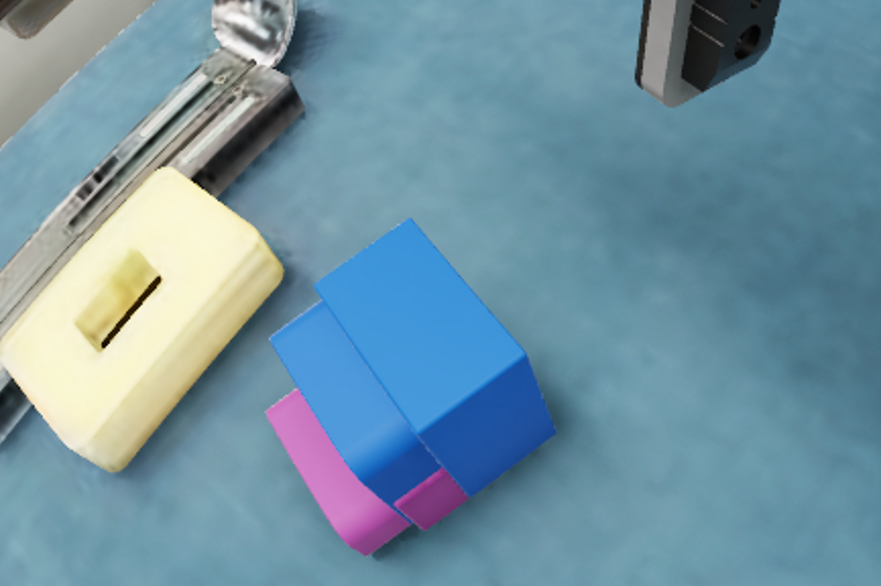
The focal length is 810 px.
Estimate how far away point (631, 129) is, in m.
0.338
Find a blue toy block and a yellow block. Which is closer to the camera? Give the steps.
Blue toy block: at (416, 318), depth ≈ 22.7 cm
Yellow block: at (180, 245), depth ≈ 29.6 cm
Compare the depths: 22.7 < 29.6
Closer to the camera: blue toy block
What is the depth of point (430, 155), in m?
0.346
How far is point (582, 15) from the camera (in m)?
0.382
